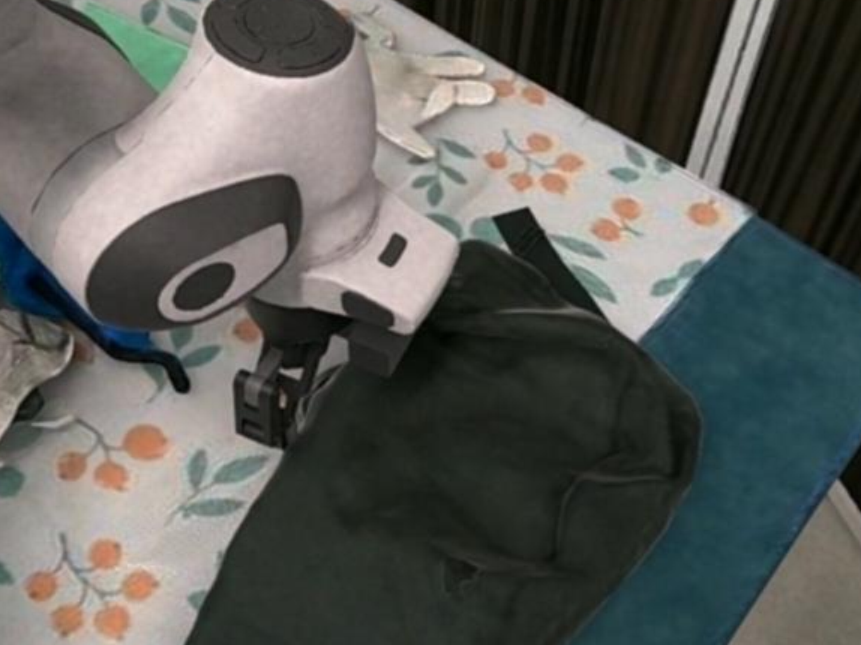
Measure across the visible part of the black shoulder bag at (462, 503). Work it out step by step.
Physical size ~ 23.2 cm
Opposite edges: (303, 422), (620, 584)
Size in the image = sqrt((620 - 303)**2 + (584 - 422)**2) = 356 px
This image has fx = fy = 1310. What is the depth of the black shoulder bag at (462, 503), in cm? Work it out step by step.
Distance = focal length * physical size / size in the image = 1310 * 23.2 / 356 = 85.4 cm
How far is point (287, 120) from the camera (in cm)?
60.6
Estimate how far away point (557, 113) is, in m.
1.133
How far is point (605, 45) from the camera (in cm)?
166.9
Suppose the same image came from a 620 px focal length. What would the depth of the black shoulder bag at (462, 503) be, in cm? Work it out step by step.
Distance = focal length * physical size / size in the image = 620 * 23.2 / 356 = 40.4 cm
